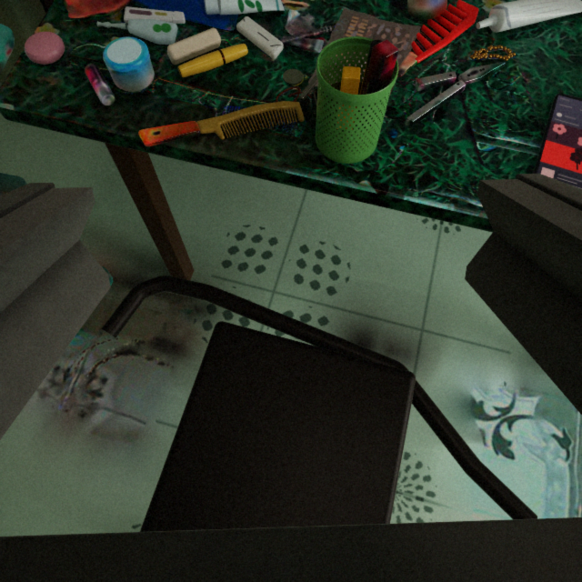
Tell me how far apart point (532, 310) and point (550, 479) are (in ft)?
4.146

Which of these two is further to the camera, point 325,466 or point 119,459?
point 119,459

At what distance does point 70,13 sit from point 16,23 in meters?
0.807

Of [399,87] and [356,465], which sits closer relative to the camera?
[399,87]

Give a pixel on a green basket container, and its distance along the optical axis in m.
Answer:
(339,151), 0.558 m

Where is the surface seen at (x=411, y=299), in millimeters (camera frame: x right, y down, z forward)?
(319, 23, 1315)

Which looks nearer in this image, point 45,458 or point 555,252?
point 555,252

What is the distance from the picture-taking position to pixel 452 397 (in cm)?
120.8

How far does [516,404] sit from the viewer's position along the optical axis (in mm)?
1202

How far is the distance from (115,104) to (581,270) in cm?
65.0

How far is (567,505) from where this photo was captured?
43.73 inches

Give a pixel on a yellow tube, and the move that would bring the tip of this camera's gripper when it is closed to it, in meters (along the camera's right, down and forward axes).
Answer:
[200,66], offset (-0.113, -0.266, 0.513)

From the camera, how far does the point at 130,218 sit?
4.644ft

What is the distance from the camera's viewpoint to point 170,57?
2.073ft

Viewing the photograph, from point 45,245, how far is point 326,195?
140.6cm

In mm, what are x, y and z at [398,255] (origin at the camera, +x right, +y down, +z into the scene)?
(297, -97, 1368)

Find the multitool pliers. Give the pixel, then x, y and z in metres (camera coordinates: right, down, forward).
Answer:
[436, 103], at (0.176, -0.228, 0.603)

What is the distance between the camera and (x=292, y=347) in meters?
0.780

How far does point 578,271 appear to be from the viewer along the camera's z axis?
6.7 cm

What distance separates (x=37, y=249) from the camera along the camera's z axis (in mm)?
73

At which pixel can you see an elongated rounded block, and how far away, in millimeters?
[181,48], 626 millimeters
